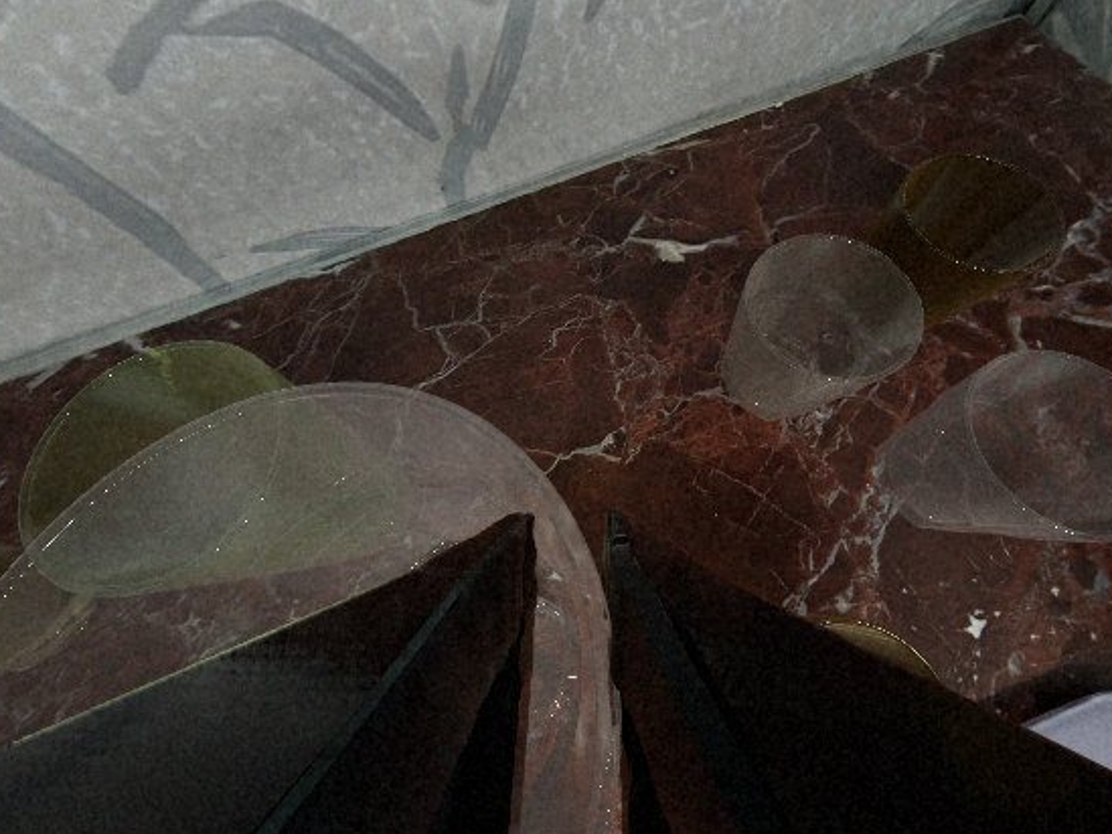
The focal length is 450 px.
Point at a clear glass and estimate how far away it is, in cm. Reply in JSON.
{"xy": [1090, 466], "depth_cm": 21.2}
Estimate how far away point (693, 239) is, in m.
0.342
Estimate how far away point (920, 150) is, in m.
0.370
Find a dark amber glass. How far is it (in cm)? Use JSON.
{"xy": [930, 227], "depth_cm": 27.7}
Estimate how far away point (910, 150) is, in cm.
37.0
